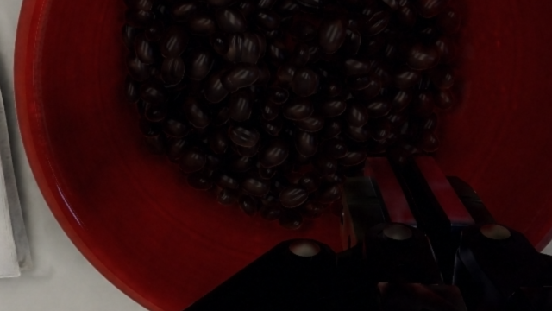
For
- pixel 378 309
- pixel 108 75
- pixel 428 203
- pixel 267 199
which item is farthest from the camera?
pixel 267 199

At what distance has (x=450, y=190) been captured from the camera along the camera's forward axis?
0.148 meters

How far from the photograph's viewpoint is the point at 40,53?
0.168m

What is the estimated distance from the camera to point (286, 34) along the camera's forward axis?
22.1 cm

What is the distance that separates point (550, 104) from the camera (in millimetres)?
195

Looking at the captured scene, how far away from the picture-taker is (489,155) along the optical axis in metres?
0.216

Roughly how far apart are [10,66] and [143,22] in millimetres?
59

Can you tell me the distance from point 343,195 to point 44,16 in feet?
0.292

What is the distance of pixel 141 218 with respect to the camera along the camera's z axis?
20.9 centimetres

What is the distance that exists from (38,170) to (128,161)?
0.129ft

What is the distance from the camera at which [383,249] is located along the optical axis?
12.2 cm

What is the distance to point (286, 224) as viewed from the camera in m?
0.227

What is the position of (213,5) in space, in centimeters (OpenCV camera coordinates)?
(-1.9, -4.6, 19.7)

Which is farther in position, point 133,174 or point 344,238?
point 133,174

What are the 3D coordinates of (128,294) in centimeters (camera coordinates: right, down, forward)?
(-4.5, 4.2, 19.5)

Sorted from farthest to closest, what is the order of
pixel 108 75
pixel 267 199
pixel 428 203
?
pixel 267 199 > pixel 108 75 > pixel 428 203

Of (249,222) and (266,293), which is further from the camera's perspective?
(249,222)

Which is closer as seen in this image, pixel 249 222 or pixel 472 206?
pixel 472 206

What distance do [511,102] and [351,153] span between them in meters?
0.052

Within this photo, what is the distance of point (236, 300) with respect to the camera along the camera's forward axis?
4.23 inches

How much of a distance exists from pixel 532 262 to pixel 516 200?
0.088 m

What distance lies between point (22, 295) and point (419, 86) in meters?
0.174

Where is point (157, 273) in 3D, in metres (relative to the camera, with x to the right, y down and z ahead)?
(-0.037, 0.037, 0.201)
